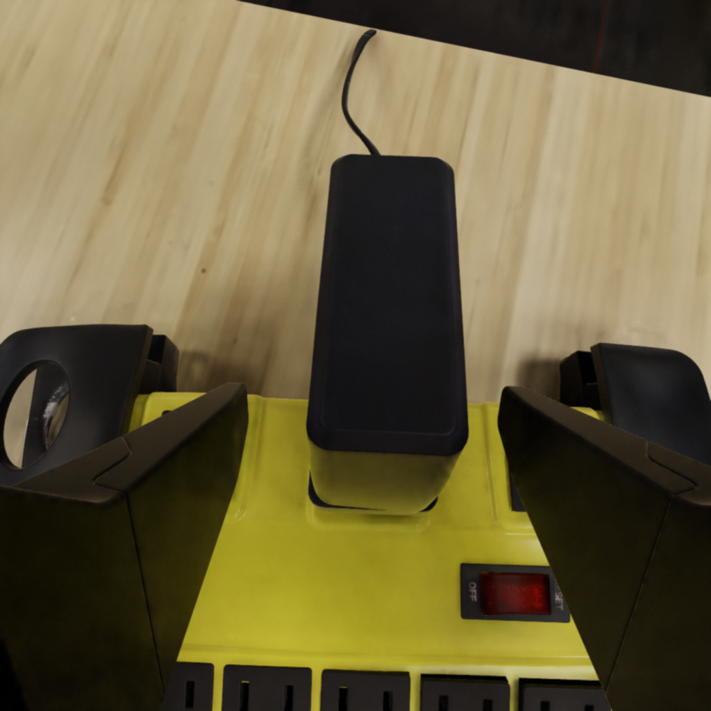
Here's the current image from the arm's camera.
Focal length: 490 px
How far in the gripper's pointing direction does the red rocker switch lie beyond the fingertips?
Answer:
0.9cm.
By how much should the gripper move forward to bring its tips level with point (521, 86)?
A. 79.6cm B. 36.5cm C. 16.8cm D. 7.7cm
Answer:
C
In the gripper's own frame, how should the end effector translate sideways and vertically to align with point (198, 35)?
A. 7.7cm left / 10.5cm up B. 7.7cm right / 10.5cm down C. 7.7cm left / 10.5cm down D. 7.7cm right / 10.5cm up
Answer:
A
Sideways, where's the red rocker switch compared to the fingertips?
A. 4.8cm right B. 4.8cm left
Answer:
A
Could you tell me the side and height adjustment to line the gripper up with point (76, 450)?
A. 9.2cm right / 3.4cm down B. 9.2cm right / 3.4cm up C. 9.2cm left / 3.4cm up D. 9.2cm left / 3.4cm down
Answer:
D
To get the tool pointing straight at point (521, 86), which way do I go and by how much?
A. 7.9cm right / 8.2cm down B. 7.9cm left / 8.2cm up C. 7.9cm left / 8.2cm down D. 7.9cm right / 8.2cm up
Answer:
D
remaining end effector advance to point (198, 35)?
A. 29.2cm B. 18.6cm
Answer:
B
